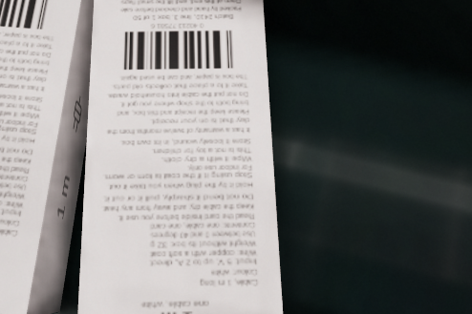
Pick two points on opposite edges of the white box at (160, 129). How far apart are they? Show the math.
Actual size ~ 6.2 cm
Endpoints: (87, 131), (271, 128)
Size in pixels = sqrt((271 - 87)**2 + (131 - 128)**2) = 184 px
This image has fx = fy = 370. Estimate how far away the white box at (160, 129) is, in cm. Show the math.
Distance from the camera = focal length * actual size / size in pixels = 370 * 6.2 / 184 = 12.5 cm
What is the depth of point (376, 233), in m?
0.145
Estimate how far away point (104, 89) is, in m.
0.127
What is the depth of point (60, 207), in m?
0.130
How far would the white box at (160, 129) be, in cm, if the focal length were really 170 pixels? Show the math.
Distance from the camera = focal length * actual size / size in pixels = 170 * 6.2 / 184 = 5.7 cm
